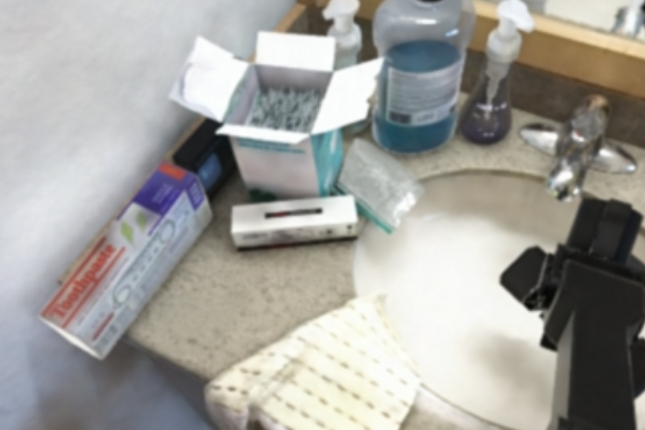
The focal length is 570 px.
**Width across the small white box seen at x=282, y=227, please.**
About 58 mm, judging by the image.

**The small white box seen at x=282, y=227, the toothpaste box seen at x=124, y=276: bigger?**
The toothpaste box is larger.

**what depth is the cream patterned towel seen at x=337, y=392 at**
Somewhere near 603 mm.

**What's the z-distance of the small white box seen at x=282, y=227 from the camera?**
I'd say 689 mm.

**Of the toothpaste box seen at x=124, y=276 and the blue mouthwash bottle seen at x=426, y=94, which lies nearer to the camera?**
It's the toothpaste box.

